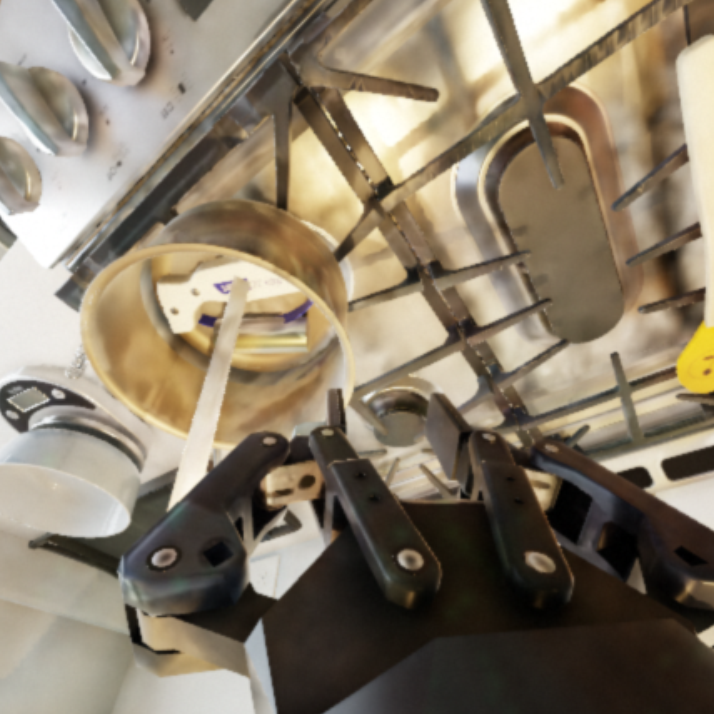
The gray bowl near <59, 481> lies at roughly 20 inches from the camera.
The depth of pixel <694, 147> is 10 inches.
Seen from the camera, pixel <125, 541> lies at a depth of 28 inches.
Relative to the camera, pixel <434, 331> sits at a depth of 18 inches.
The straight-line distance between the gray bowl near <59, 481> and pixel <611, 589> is 26 inches.
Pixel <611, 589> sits 3 inches from the camera.
